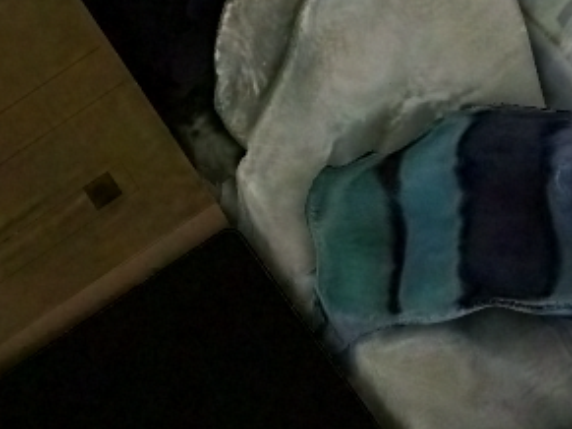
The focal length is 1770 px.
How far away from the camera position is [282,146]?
1330mm

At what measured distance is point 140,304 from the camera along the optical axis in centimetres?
132.9

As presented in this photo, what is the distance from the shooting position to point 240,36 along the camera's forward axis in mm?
1336

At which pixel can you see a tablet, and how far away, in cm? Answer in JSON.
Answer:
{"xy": [8, 343], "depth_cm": 133.0}

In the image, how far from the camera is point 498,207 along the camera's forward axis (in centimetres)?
125.0

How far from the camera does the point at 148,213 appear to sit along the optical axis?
1.332 metres

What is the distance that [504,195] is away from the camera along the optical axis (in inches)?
49.26

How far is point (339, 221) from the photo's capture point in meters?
1.299

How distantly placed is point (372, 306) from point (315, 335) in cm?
4.8

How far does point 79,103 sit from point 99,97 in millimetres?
15

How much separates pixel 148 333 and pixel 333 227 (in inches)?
6.23

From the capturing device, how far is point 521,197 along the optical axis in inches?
49.00

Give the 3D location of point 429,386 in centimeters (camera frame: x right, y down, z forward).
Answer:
(10.1, 12.1, 125.6)

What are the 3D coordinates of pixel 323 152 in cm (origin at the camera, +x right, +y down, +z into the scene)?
(2.8, -4.6, 131.2)

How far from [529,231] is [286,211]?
19.3 centimetres

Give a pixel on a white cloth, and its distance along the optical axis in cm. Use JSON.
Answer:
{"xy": [307, 71], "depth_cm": 131.1}
